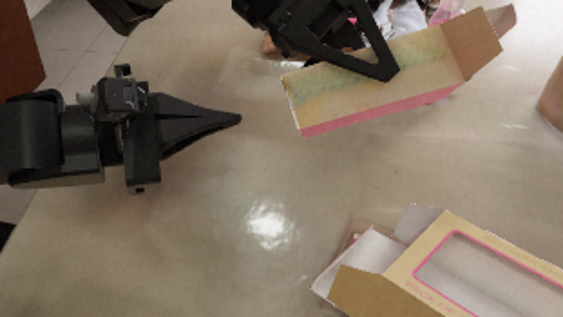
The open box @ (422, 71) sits 437mm from the camera.
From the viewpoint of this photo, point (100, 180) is 426mm away.
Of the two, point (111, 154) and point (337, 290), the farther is point (337, 290).
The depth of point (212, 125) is 433mm.
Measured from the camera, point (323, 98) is 442mm away.
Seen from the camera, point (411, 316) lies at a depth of 444mm.
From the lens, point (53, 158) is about 395mm away.
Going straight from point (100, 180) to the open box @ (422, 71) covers 263mm.
